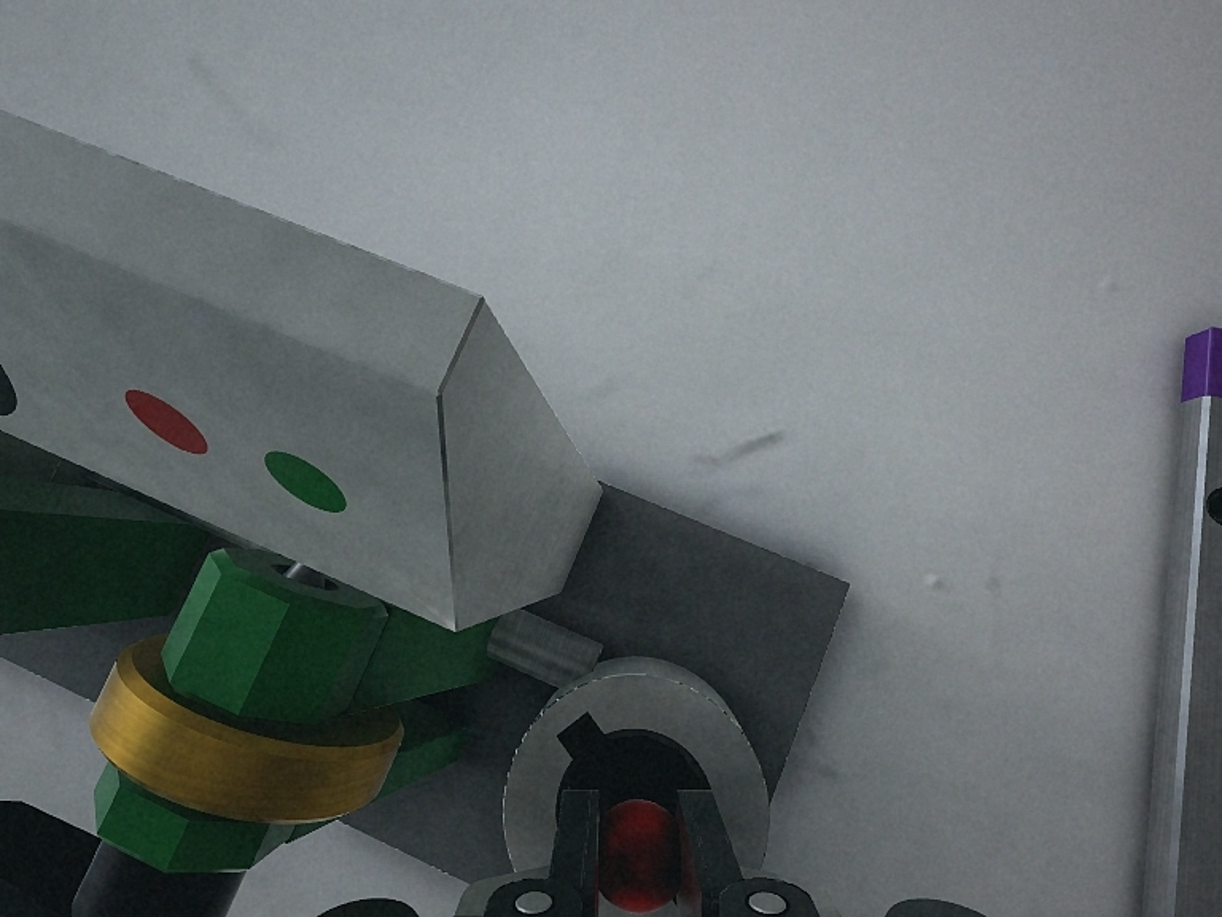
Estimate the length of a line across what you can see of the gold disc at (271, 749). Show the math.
Real size: about 4.4 cm
Opposite edges: (100, 694), (381, 785)
Size in pixels = sqrt((381 - 100)^2 + (785 - 694)^2) = 295 px
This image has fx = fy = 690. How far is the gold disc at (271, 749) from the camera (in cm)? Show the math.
Distance from the camera = focal length * real size / size in pixels = 690 * 4.4 / 295 = 10.3 cm
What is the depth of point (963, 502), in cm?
19.3
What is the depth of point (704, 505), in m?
0.197
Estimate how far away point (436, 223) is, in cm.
21.3
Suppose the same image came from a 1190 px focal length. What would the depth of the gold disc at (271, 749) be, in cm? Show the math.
Distance from the camera = focal length * real size / size in pixels = 1190 * 4.4 / 295 = 17.7 cm
